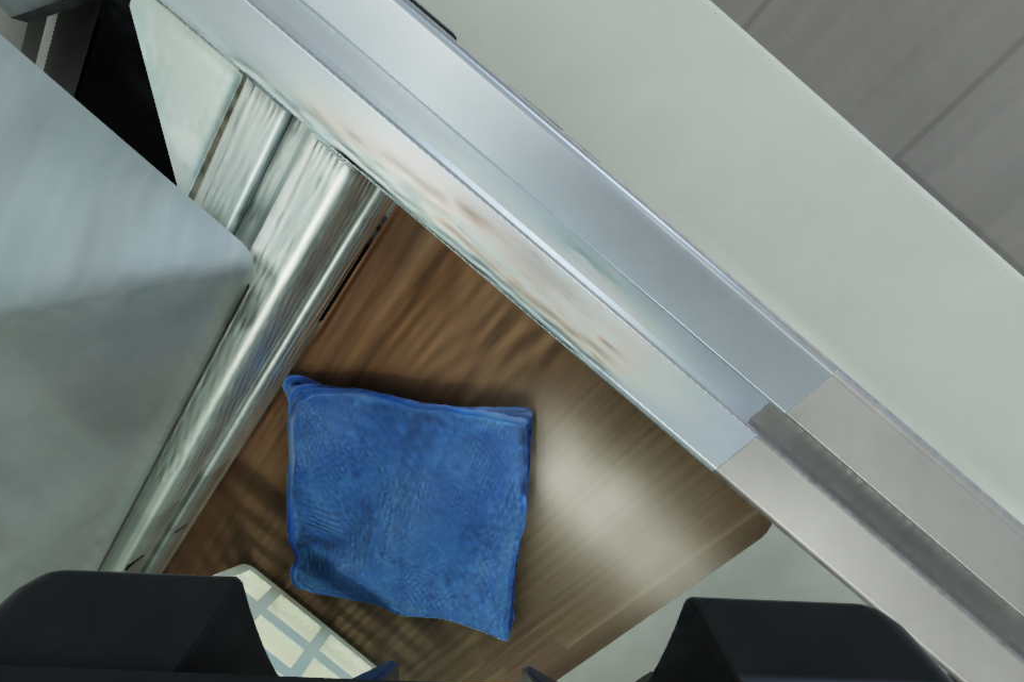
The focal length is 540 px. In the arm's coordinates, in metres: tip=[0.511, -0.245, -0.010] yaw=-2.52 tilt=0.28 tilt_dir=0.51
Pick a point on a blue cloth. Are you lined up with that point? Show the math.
Blue cloth: at (368, 500)
Going straight down, the gripper lands at: (509, 549)
Gap right in the image ≈ -0.060 m
Gap up in the image ≈ 0.007 m
Image right, in the arm's axes = (cos(yaw), sin(yaw)) = (cos(-2.52), sin(-2.52)) = (-0.813, -0.582)
Image up, in the arm's axes = (-sin(yaw), cos(yaw)) = (0.582, -0.813)
Move = gap right × image right + gap up × image up = -0.060 × (-0.813, -0.582) + 0.007 × (0.582, -0.813) = (0.053, 0.029) m
Goal = tip + move = (0.511, -0.245) + (0.053, 0.029) = (0.564, -0.216) m
Distance to move = √(0.053² + 0.029²) = 0.060 m
Lined up (within 0.02 m)? 0.060 ≥ 0.02, so no
